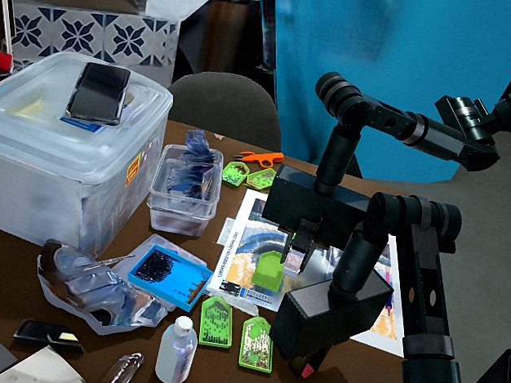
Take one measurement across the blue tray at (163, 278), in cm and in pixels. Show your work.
Actual size ≈ 11.3 cm
Edge pixels: (140, 259), (202, 292)
Apparent size = √((202 - 140)² + (292 - 259)²) = 70 px
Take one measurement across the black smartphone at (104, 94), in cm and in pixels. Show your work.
Actual size ≈ 8.4 cm
Edge pixels: (74, 88), (125, 99)
Apparent size = √((125 - 74)² + (99 - 88)²) = 52 px
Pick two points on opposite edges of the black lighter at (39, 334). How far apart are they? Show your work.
Actual size ≈ 8.1 cm
Edge pixels: (16, 331), (78, 340)
Apparent size = √((78 - 16)² + (340 - 331)²) = 63 px
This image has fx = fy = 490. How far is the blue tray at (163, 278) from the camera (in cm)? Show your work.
Distance from the camera = focal length · actual size / apparent size = 490 · 11.3 / 70 = 79.1 cm
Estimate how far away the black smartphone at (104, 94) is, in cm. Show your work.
Distance from the camera = focal length · actual size / apparent size = 490 · 8.4 / 52 = 79.2 cm
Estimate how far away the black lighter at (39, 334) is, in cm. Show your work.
Distance from the camera = focal length · actual size / apparent size = 490 · 8.1 / 63 = 63.0 cm
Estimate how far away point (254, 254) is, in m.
0.894
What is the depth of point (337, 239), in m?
0.767
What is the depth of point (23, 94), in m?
0.781
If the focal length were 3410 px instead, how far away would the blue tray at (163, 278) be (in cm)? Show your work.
Distance from the camera = focal length · actual size / apparent size = 3410 · 11.3 / 70 = 550.5 cm
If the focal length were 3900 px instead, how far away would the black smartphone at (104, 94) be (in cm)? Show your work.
Distance from the camera = focal length · actual size / apparent size = 3900 · 8.4 / 52 = 630.0 cm
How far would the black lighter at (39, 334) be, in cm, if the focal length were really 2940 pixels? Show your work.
Distance from the camera = focal length · actual size / apparent size = 2940 · 8.1 / 63 = 378.0 cm
